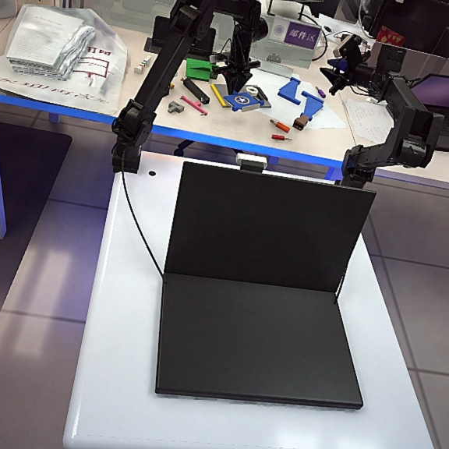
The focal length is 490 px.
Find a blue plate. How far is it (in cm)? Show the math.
Pixel: (236, 100)
Edges: (226, 99), (263, 104)
Apparent size = sqrt((263 - 226)^2 + (104 - 99)^2) = 37 px
Real size ≈ 11.4 cm
Depth = focal length * real size / apparent size = 490 * 11.4 / 37 = 151.0 cm
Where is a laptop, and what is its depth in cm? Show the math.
Pixel: (263, 238)
Edges: (258, 402), (276, 175)
Apparent size = sqrt((276 - 258)^2 + (402 - 175)^2) = 228 px
Real size ≈ 41.0 cm
Depth = focal length * real size / apparent size = 490 * 41.0 / 228 = 88.1 cm
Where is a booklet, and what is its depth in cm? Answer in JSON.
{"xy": [37, 70], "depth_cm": 140.6}
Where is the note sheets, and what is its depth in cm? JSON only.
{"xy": [372, 122], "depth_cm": 170.1}
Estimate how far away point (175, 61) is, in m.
1.15
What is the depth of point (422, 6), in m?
1.80
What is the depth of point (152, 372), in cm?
86.2
